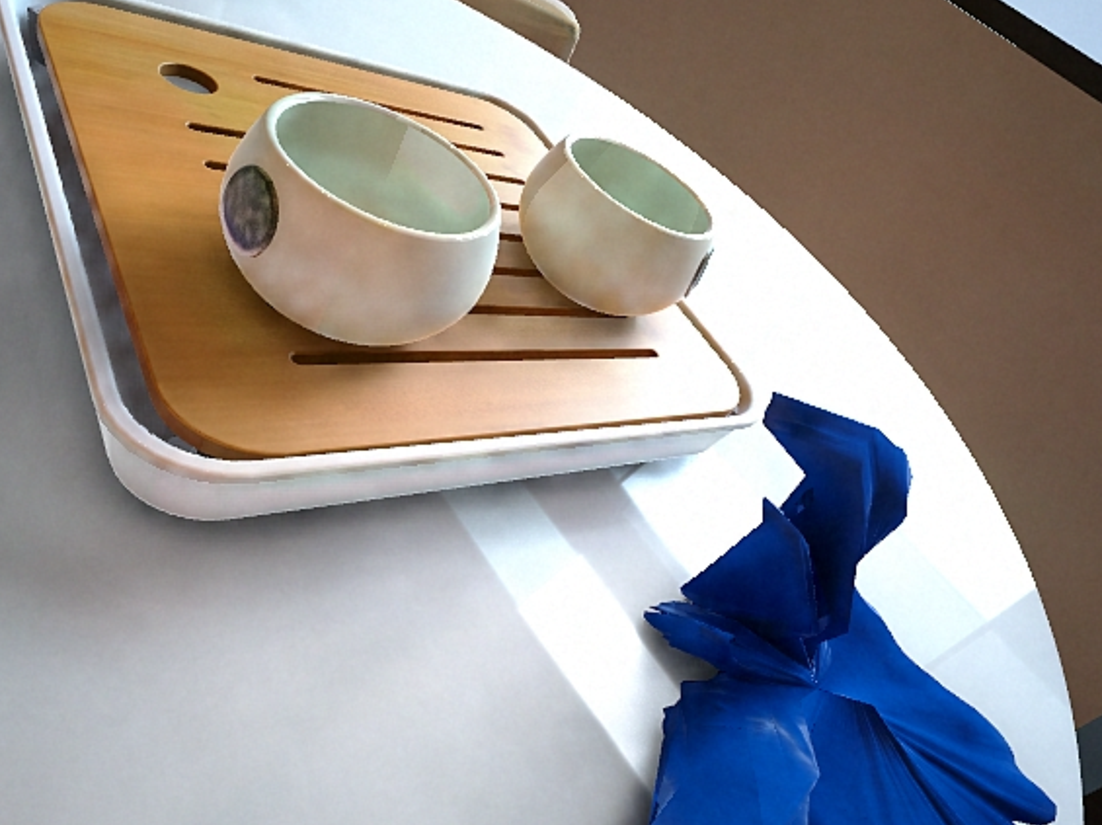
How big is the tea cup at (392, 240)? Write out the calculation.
Actual size ~ 6.2 cm
Edge pixels: (230, 159), (485, 287)
Size in pixels = sqrt((485 - 230)**2 + (287 - 159)**2) = 285 px
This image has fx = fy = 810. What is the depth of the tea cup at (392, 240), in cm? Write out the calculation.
Depth = focal length * actual size / size in pixels = 810 * 6.2 / 285 = 17.6 cm
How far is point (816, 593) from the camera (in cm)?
19.2
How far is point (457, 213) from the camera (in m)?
0.220
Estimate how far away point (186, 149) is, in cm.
22.5
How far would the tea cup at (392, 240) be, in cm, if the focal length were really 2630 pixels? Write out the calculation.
Depth = focal length * actual size / size in pixels = 2630 * 6.2 / 285 = 57.2 cm
